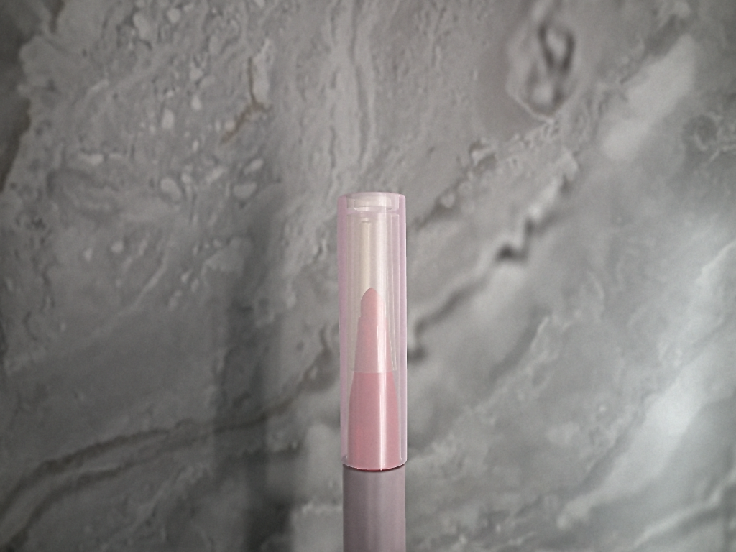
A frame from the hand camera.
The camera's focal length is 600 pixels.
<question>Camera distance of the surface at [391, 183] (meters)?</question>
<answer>About 0.138 meters</answer>
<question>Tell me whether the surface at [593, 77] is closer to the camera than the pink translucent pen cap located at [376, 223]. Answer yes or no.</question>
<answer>No</answer>
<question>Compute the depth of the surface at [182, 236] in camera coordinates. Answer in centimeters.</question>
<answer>About 13.7 centimeters</answer>
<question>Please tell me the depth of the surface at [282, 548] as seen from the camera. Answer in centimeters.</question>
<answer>About 13.6 centimeters</answer>
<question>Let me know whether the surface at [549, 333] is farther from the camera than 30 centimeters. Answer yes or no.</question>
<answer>No</answer>
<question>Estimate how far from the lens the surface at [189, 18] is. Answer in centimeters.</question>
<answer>About 13.8 centimeters</answer>
